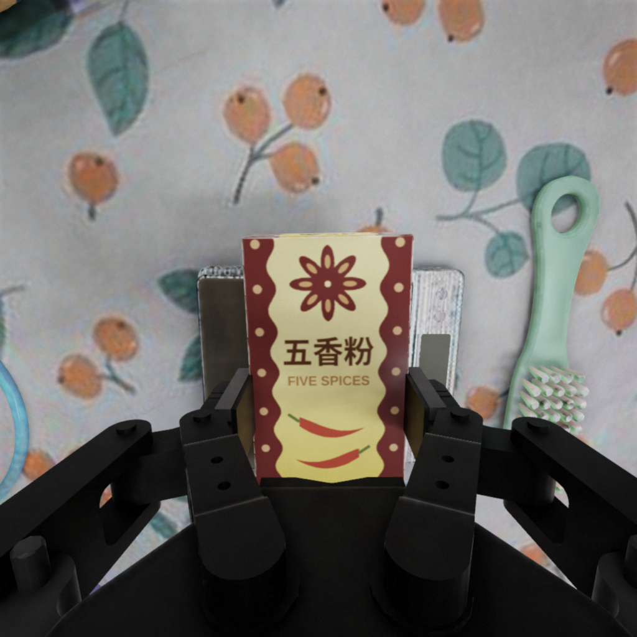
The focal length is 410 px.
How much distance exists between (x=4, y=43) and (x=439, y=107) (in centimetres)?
19.0

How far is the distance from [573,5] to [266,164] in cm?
14.8

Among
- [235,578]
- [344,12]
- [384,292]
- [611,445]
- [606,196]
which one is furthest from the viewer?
[611,445]

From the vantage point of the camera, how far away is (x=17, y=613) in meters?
0.065

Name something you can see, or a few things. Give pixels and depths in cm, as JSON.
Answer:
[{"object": "green brush", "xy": [557, 275], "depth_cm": 19.7}, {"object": "light blue ring", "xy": [19, 447], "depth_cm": 21.4}]

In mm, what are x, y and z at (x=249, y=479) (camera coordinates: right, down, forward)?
(-13, 31, 78)

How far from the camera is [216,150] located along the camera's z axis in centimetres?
18.6

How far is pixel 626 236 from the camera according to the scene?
0.198 metres

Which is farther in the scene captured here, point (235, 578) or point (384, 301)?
point (384, 301)

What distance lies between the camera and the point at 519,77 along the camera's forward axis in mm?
181

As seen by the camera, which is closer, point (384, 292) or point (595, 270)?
point (384, 292)

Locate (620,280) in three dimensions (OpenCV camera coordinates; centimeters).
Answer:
(15.1, -1.9, 20.4)

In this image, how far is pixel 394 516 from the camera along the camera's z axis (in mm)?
64

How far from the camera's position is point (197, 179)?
189 mm

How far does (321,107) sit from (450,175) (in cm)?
6.7

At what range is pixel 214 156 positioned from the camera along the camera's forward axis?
0.187 metres

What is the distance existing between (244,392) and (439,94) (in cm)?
15.5

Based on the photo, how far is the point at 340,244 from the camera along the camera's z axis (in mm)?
134
